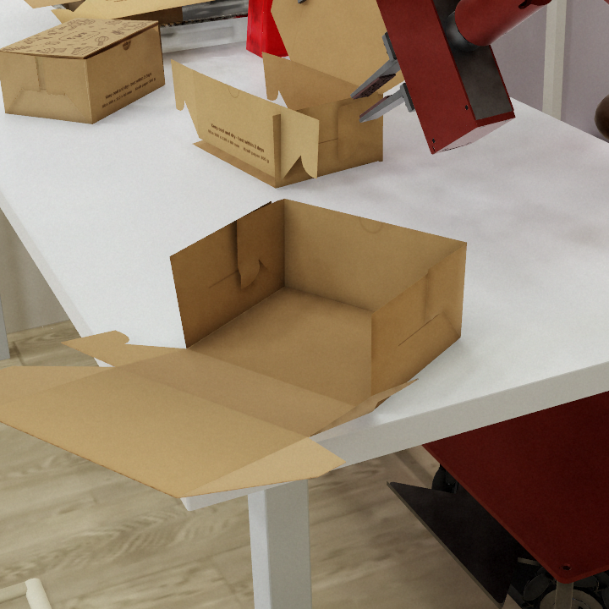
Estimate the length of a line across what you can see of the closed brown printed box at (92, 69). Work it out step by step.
Physical size ~ 20.2 cm
Endpoints: (0, 79), (163, 63)
Apparent size = sqrt((163 - 0)**2 + (79 - 63)**2) = 164 px
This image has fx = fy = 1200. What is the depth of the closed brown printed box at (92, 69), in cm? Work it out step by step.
Distance = focal length * physical size / apparent size = 1200 * 20.2 / 164 = 147.8 cm
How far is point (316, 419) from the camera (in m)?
0.78
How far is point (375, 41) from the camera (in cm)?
121.7
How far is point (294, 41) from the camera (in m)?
1.32
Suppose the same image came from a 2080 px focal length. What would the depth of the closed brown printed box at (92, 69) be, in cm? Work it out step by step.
Distance = focal length * physical size / apparent size = 2080 * 20.2 / 164 = 256.2 cm
